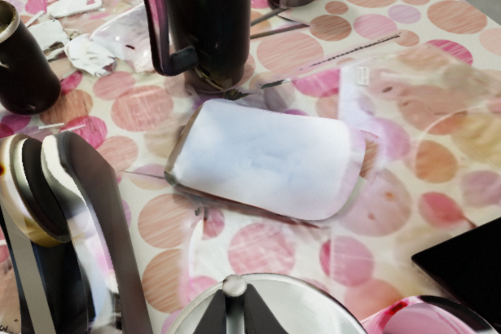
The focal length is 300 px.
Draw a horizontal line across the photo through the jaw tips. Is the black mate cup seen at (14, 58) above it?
Yes.
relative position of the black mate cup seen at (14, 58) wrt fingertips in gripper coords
That's 21.9 centimeters to the left, 8.0 centimeters up and 25.5 centimeters forward.
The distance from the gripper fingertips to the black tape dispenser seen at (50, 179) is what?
17.5 centimeters.
